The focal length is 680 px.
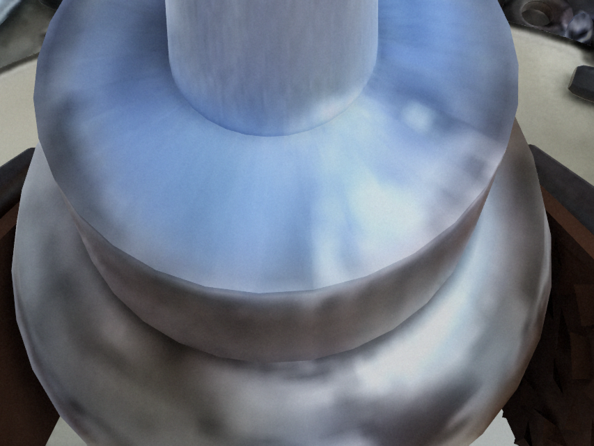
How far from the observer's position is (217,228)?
0.03 metres

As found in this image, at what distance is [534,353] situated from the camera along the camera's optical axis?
2.59 inches

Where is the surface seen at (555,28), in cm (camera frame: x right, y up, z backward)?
(7.8, 5.9, -20.8)

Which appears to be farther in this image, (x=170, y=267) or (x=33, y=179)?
(x=33, y=179)

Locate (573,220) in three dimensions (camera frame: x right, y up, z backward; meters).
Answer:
(0.025, 0.000, -0.061)

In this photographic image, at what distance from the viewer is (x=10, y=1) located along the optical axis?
0.22 metres

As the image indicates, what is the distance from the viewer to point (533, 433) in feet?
0.22

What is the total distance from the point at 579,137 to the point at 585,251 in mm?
142

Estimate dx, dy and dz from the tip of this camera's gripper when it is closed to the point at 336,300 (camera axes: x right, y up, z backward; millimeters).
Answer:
(4, -1, 53)

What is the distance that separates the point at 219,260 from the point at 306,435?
1.9 centimetres

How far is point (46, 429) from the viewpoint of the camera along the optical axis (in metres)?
0.07

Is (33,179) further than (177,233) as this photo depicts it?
Yes

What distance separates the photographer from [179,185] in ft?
0.11

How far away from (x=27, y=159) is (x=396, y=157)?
0.06 m

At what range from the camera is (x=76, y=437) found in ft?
0.52

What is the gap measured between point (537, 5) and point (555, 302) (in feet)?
0.58

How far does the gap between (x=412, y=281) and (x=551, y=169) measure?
4.2 cm

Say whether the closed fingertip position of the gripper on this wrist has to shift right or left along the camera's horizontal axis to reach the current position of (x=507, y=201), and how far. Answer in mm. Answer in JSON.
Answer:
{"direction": "right", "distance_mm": 18}

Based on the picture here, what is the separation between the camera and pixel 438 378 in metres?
0.05

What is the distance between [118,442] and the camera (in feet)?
0.17

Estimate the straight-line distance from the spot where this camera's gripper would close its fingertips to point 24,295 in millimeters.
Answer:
40

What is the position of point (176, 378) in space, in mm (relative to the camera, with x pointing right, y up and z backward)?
(-8, -11, -46)
